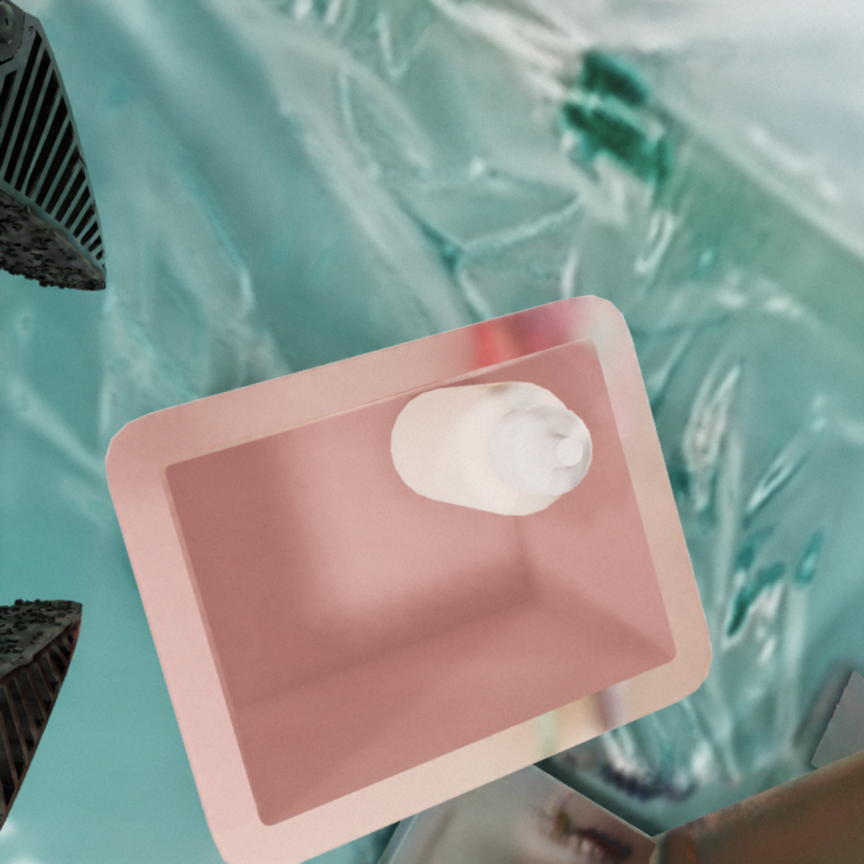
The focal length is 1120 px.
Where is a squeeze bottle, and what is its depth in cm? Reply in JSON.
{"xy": [528, 439], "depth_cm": 27.1}
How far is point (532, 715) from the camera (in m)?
0.283
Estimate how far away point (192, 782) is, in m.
0.335
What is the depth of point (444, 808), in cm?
35.1
